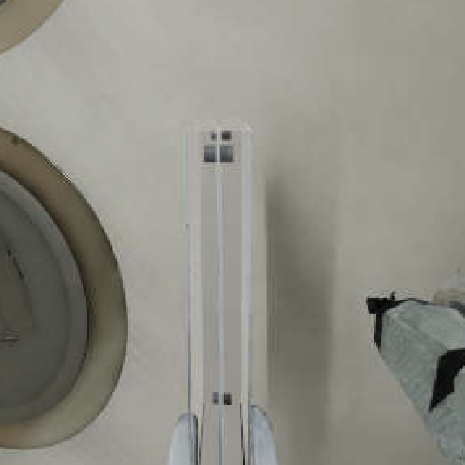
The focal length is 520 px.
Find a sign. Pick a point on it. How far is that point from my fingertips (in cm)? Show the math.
Where the fingertips would meet: pixel (178, 331), depth: about 10.7 cm
Sign: pixel (211, 316), depth: about 17.6 cm
Forward = object depth - fingertip depth = 17.6 - 10.7 = 6.9 cm
Right of the fingertips: about 1.2 cm
Down from the fingertips: about 1.6 cm
Straight-line distance = sqrt(forward^2 + right^2 + down^2) = sqrt(6.9^2 + 1.2^2 + 1.6^2) = 7.2 cm
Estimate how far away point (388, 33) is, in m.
0.296
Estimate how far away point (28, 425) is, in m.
0.456
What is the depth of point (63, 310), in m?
0.416
